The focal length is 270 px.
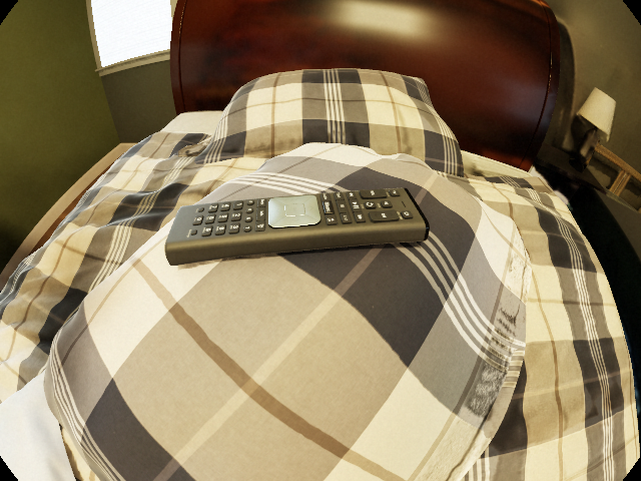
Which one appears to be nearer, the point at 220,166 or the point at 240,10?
the point at 220,166

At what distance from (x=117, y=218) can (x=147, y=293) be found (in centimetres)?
42.7

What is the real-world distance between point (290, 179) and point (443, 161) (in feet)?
1.637

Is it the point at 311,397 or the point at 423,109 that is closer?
the point at 311,397

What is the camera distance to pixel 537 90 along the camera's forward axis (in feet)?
2.216

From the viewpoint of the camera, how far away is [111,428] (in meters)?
0.109

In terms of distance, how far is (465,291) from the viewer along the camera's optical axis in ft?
0.718

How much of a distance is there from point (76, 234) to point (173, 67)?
0.927m

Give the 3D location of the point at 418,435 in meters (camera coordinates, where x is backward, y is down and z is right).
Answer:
(-0.155, 0.148, 0.074)

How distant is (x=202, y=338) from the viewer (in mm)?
146

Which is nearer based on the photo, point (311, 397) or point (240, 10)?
point (311, 397)

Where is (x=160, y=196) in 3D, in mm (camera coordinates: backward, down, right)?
(-489, -92, -338)

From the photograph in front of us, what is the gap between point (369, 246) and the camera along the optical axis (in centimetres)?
19.2

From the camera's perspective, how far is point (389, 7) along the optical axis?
675mm

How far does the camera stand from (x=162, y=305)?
16.0cm

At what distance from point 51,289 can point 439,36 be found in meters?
1.318

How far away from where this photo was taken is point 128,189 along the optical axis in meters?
0.541
